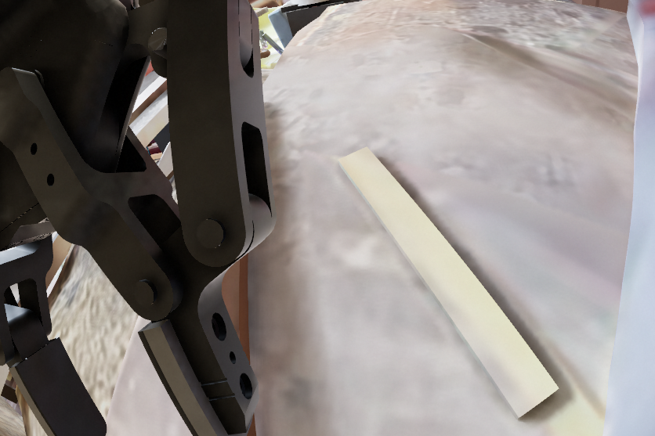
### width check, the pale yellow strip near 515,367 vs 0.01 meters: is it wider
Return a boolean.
true

